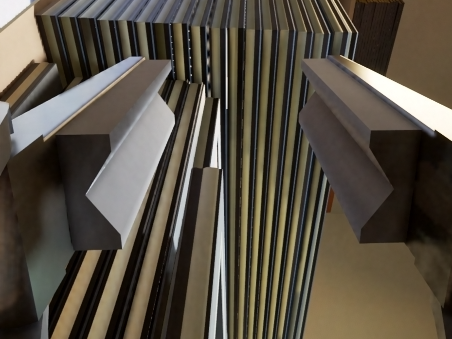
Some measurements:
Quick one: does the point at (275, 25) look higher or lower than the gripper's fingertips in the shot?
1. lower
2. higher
2
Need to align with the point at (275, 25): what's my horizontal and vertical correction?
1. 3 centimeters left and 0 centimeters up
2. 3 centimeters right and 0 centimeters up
2
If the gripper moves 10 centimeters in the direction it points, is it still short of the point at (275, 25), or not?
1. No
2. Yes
2
